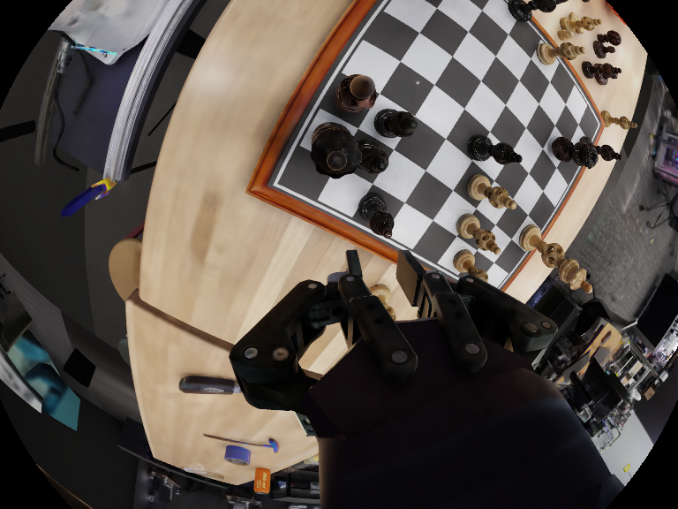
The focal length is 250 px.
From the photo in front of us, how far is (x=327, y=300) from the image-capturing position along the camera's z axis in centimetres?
11.6

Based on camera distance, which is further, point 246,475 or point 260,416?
point 246,475

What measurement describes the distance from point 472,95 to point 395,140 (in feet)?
0.324

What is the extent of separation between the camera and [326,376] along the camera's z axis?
0.071m

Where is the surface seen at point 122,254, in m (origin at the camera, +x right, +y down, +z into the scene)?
(-0.696, -0.001, 0.607)

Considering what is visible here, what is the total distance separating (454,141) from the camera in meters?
0.219

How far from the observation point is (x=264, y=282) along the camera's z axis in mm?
310

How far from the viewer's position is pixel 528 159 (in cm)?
22.7

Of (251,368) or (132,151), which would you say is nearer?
(251,368)

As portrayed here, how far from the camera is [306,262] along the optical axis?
29.9 cm

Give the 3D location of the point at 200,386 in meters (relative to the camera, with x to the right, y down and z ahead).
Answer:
(-0.264, 0.252, 0.389)

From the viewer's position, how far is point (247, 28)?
0.554 ft

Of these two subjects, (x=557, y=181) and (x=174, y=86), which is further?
(x=174, y=86)

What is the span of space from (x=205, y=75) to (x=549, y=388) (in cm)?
32.0

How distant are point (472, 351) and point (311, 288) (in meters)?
0.073

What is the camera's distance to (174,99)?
0.937m

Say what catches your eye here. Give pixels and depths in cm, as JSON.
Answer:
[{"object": "dark utility knife", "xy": [221, 388], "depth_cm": 39.4}]

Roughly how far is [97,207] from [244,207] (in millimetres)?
1793
